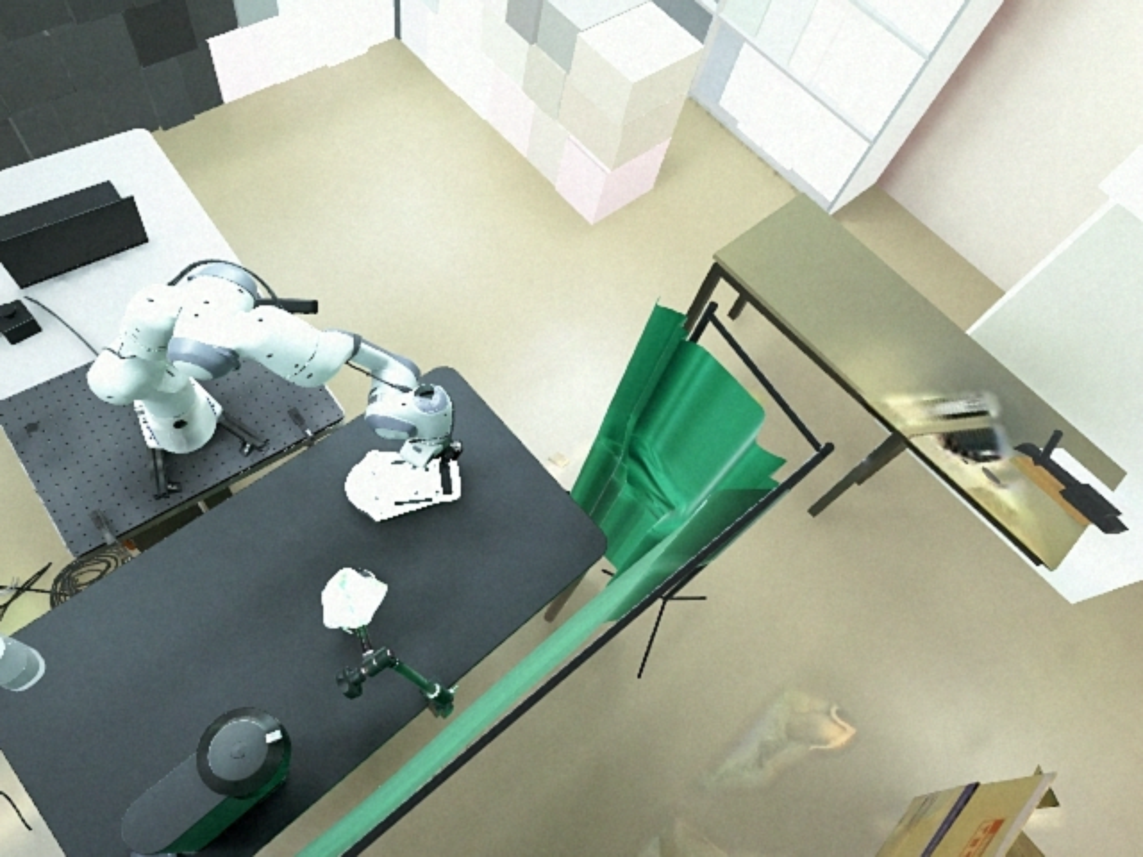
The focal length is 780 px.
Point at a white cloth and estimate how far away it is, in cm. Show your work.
Location: (361, 597)
Edge pixels: (334, 628), (363, 576)
Apparent size = √((363 − 334)² + (628 − 576)²) = 60 px
Real size ≈ 13.1 cm
Distance = focal length × real size / apparent size = 780 × 13.1 / 60 = 170.3 cm
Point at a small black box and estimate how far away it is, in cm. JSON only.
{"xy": [24, 327], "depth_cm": 196.8}
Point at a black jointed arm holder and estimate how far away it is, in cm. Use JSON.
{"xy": [343, 677], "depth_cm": 155.8}
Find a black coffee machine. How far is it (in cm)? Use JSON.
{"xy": [238, 745], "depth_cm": 138.8}
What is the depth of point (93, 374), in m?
1.544
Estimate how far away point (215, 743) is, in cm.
138.4
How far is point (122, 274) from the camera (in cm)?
214.1
